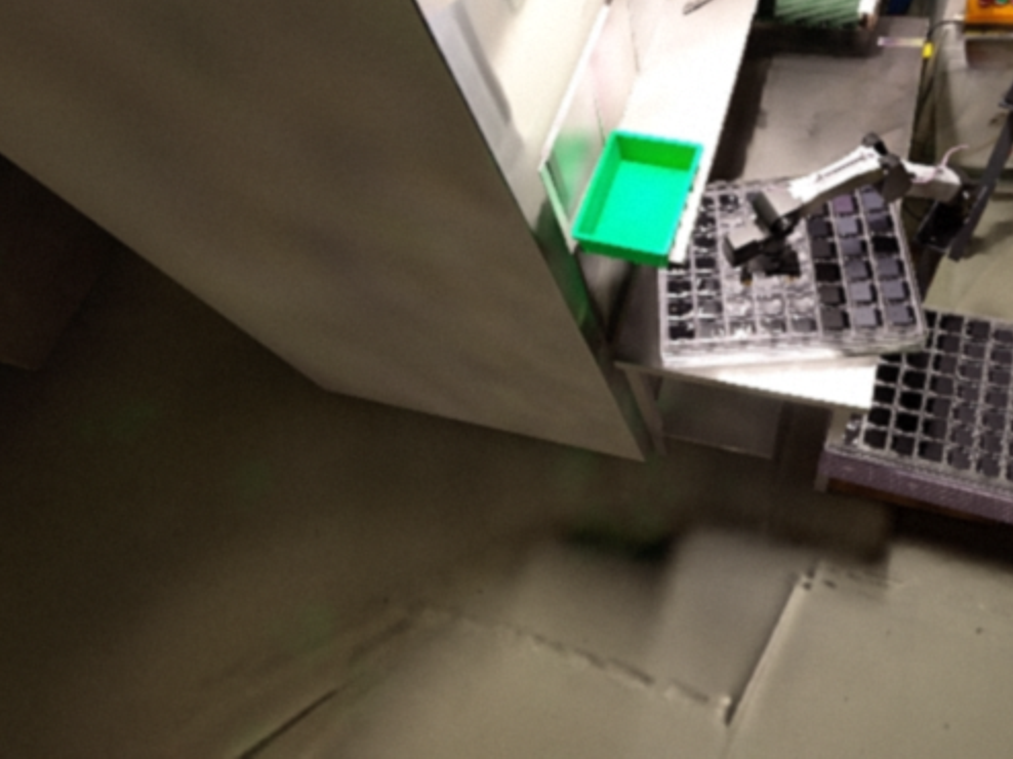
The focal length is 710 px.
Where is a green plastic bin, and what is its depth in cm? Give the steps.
Position in the image: (638, 212)
Edges: (617, 258), (656, 137)
Span in the image = sqrt((656 - 617)**2 + (258 - 137)**2) = 127 px
Actual span ~ 23.9 cm
Depth = focal length * actual span / span in the image = 710 * 23.9 / 127 = 133.6 cm
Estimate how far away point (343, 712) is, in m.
2.200
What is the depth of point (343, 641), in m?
2.299
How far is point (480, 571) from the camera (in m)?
2.309
